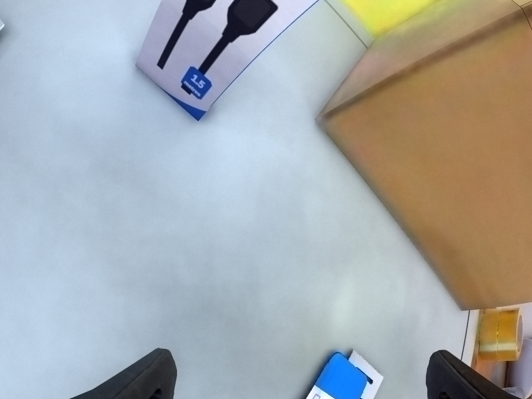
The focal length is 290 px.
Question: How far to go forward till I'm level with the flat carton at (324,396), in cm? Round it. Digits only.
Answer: 7

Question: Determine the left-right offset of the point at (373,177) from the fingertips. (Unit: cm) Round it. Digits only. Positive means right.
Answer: +7

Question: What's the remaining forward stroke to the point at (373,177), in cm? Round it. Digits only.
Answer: 22

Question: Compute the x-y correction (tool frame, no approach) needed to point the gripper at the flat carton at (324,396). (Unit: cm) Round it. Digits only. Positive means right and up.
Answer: +2, -13

